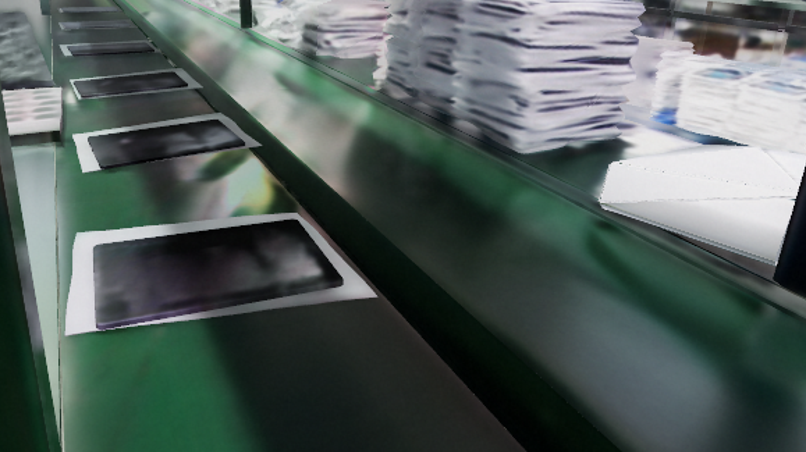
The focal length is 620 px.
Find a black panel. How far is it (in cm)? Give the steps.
Pixel: (180, 259)
Edge pixels: (94, 287), (321, 250)
Apparent span = √((321 - 94)² + (287 - 250)²) = 230 px
Real span ≈ 23.2 cm
Distance = focal length × real span / apparent span = 620 × 23.2 / 230 = 62.5 cm
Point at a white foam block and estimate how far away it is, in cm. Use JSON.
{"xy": [738, 219], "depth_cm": 66.4}
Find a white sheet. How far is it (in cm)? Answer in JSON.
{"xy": [77, 321], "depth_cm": 55.1}
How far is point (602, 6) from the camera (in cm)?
98.8
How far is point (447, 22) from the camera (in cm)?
118.3
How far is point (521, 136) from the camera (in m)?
1.01
